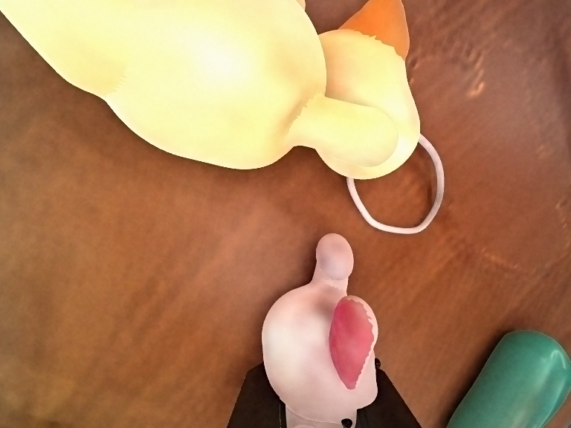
From where this photo was taken, how far away is the plush toy at x=326, y=338? In meters, please.
Answer: approx. 0.070 meters
In this picture, how far from the camera is the yellow toy at x=262, y=56? In meters, please.
Answer: approx. 0.042 meters
What's the depth to the surface at x=546, y=349? In meters, please.
Answer: approx. 0.119 meters
Of the surface at x=1, y=351 and the surface at x=539, y=89, which is a longer way from the camera?
Answer: the surface at x=539, y=89
How far off is the surface at x=1, y=418 from whoever took this picture? In meters, please.
Answer: approx. 0.076 meters
What is the depth value of the surface at x=561, y=313? In meters, please.
Answer: approx. 0.148 meters
